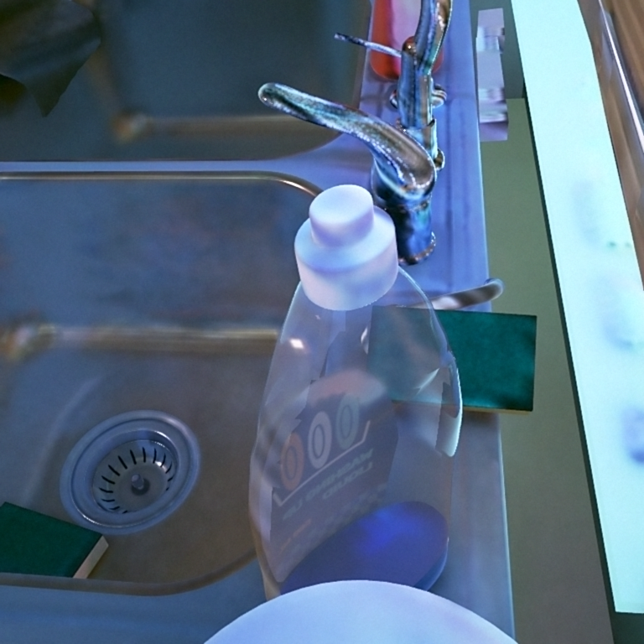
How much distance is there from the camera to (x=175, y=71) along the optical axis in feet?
3.153

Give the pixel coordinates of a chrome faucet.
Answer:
(400, 178)

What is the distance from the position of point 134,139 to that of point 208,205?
0.431m

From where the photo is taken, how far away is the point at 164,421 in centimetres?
69.3

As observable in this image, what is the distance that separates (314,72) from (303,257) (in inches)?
32.06

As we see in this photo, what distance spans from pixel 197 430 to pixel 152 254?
0.578ft

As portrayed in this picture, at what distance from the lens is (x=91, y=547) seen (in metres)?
0.582

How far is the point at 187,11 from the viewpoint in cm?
90.2

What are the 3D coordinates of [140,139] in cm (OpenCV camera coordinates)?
(-25.9, -26.0, 100.5)

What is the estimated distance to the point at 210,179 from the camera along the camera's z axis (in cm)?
61.8

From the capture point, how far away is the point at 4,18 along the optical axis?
82.6cm

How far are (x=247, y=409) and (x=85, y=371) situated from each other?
0.602 ft

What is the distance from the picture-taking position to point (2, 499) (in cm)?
64.1

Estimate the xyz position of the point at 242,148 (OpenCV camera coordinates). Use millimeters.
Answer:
(-110, -241, 979)

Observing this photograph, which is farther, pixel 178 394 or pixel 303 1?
pixel 303 1

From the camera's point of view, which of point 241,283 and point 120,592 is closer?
point 120,592

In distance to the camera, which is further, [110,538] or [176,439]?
[176,439]

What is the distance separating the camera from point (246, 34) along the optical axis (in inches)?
36.01
